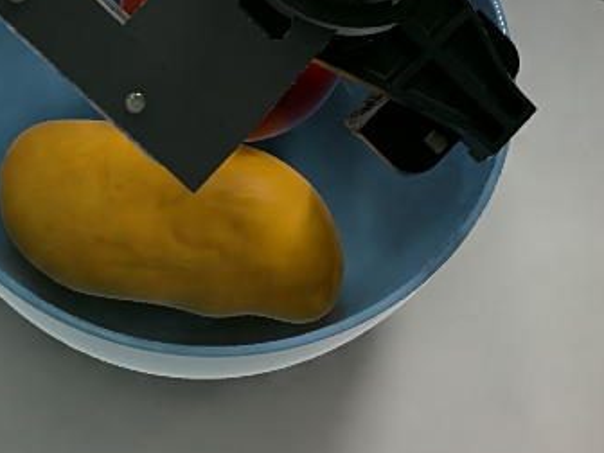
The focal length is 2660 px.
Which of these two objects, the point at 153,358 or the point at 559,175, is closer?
the point at 153,358

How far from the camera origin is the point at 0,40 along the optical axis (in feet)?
2.999

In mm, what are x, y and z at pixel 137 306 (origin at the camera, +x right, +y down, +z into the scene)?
(-56, 27, 908)

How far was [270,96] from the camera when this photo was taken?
2.448 feet

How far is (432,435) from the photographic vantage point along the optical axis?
910 millimetres

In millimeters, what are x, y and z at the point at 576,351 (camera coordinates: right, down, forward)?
(96, 44, 928)

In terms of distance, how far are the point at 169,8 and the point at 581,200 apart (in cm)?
25.7

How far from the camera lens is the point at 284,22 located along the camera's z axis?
2.477 ft

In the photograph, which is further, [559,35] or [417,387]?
[559,35]

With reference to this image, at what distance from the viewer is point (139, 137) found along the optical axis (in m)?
0.744

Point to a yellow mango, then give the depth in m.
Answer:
(88, 229), 0.865 m

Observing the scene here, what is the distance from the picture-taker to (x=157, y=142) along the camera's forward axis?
0.744 meters

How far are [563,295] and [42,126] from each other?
0.637 ft

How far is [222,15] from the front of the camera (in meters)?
0.743

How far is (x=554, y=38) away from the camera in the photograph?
3.213 feet

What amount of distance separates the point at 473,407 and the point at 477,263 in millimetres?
54

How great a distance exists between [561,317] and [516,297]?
0.056ft
